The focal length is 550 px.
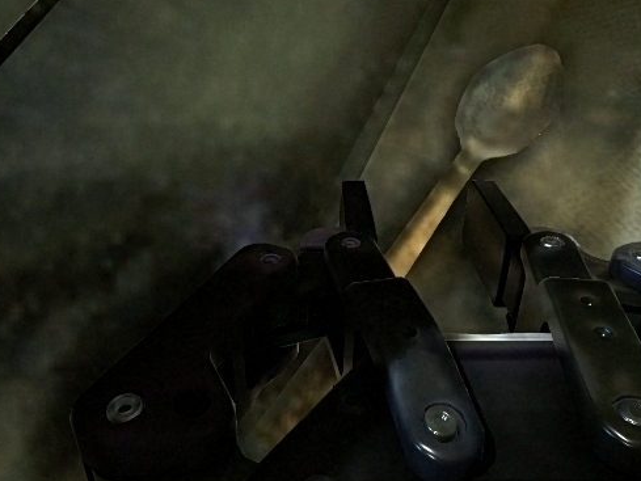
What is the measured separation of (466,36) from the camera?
0.220 m

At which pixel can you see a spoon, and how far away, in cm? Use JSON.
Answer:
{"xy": [510, 113], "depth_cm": 19.9}

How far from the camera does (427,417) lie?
7.4 cm

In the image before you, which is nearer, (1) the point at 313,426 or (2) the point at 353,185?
(1) the point at 313,426

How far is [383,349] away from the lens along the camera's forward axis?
8.7 cm

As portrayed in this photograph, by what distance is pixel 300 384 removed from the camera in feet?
0.523

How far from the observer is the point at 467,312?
0.559 feet

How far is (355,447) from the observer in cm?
7.8

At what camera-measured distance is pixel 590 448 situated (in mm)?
79

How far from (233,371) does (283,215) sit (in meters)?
0.056

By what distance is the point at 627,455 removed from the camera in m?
0.072

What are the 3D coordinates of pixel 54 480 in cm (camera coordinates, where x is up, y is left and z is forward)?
(-4.0, 4.5, 9.3)

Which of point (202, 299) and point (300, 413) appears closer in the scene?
point (202, 299)

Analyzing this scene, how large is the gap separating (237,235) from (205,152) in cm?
3.0

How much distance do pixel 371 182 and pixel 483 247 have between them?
0.052 meters

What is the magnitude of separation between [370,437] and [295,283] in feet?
0.152

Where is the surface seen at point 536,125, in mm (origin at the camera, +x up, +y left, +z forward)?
(40, -75, 192)

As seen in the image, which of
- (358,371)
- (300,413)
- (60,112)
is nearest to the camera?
(60,112)
